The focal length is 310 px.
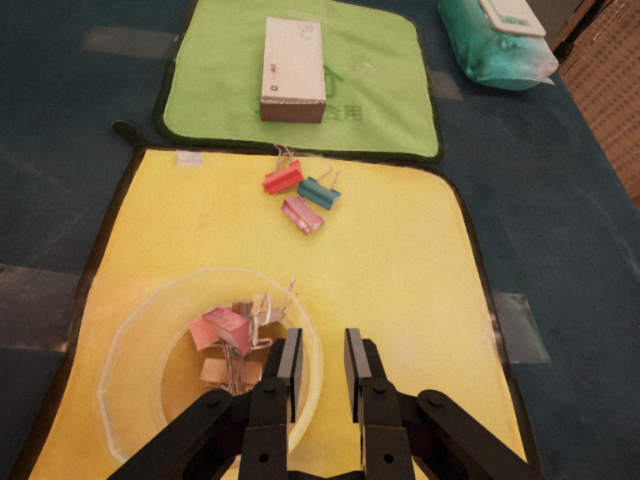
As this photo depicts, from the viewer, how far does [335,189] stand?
0.873 ft

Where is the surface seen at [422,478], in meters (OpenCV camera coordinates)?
(0.059, 0.137, 0.176)

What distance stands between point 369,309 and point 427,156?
16.9cm

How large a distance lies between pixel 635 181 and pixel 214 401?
112.5 centimetres

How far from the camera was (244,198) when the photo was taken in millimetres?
250

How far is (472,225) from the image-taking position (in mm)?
265

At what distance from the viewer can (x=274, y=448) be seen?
8.2 centimetres

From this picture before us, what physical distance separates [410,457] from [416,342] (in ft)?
0.46

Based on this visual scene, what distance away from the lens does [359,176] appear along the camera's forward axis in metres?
0.28

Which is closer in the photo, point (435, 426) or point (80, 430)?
point (435, 426)

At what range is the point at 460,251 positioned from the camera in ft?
0.83

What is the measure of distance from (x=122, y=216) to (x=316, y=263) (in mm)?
150

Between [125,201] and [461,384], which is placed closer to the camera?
[461,384]

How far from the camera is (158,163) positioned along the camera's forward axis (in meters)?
0.26

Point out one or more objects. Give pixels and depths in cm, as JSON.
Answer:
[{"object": "white box", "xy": [290, 58], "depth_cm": 30.1}, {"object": "binder clip", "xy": [213, 372], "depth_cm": 17.0}]

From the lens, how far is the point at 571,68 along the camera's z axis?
0.90 meters

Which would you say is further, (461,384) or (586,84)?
(586,84)

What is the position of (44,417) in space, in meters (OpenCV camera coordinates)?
(-0.151, 0.097, 0.167)
